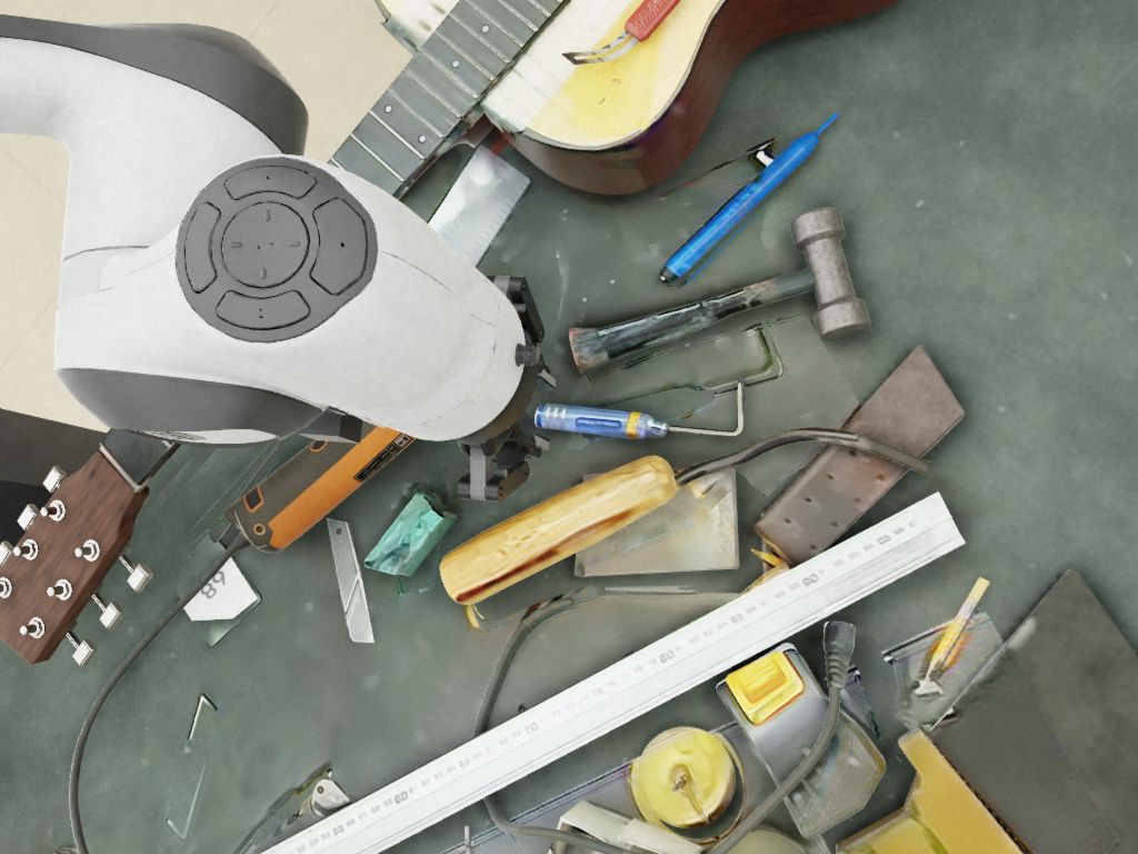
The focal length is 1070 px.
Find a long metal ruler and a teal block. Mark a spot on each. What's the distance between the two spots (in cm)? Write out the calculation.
Long metal ruler: at (765, 605), depth ≈ 65.2 cm
Teal block: at (398, 542), depth ≈ 71.6 cm
Gap across the image ≈ 23.6 cm
Depth gap = 71.6 - 65.2 = 6.4 cm
Total distance = √(gap across the image² + depth gap²) = √(23.6² + 6.4²) = 24.5 cm
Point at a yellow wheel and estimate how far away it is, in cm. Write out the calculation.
Location: (691, 768)
Opposite edges: (686, 726), (686, 828)
Size in the image = 828 - 726 = 102 px
Real size ≈ 6.1 cm
Distance = focal length · real size / size in the image = 1070 · 6.1 / 102 = 64.0 cm
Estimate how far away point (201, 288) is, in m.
0.377
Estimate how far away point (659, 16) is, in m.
0.638
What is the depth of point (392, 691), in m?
0.733
